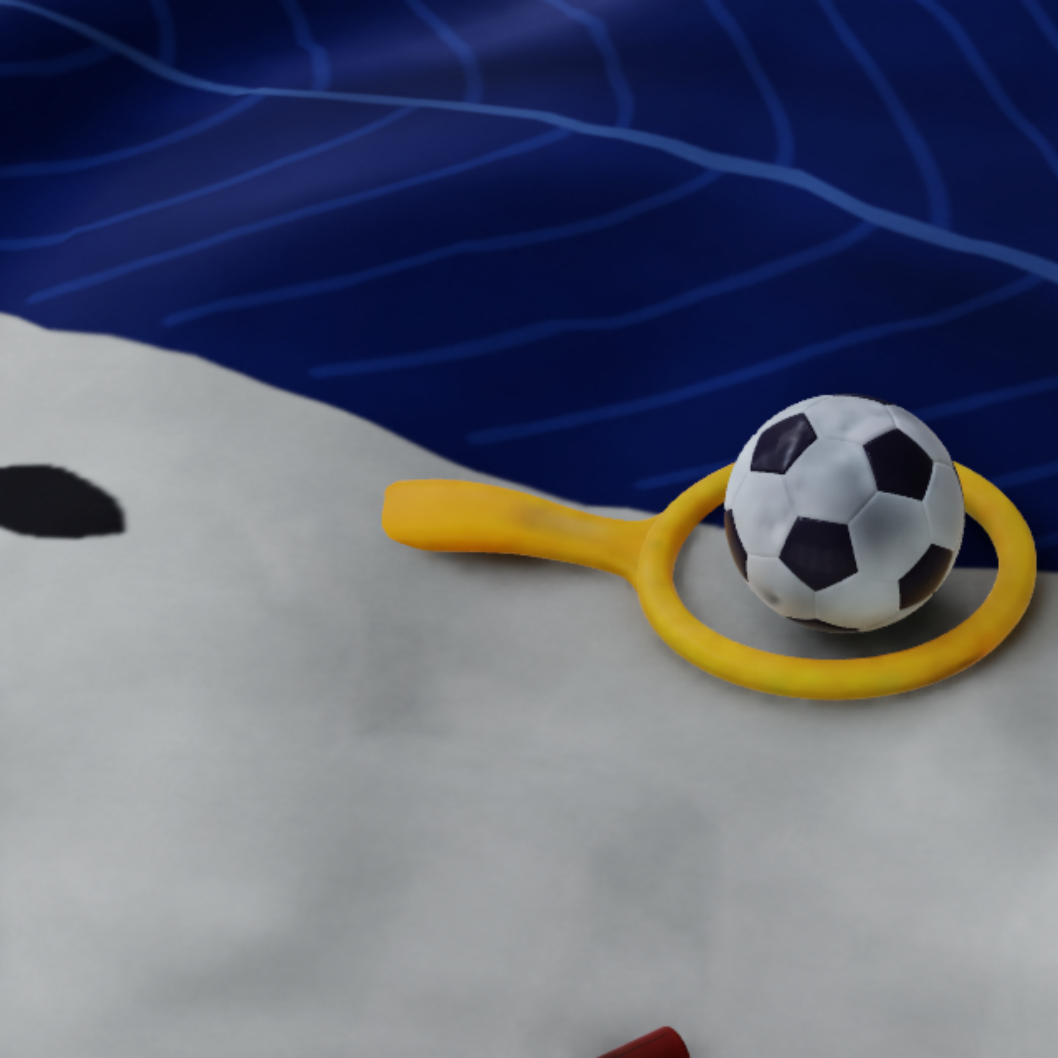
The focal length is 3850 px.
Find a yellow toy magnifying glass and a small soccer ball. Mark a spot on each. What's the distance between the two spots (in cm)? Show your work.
Yellow toy magnifying glass: pixel (505, 519), depth ≈ 60.3 cm
Small soccer ball: pixel (804, 493), depth ≈ 56.4 cm
Difference in the image plane ≈ 4.4 cm
Depth difference = 60.3 - 56.4 = 3.9 cm
Straight-line distance = sqrt(difference in the image plane^2 + depth difference^2) = sqrt(4.4^2 + 3.9^2) = 5.9 cm
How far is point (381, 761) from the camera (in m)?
0.561
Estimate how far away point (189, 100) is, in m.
0.712
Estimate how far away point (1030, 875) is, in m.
0.538
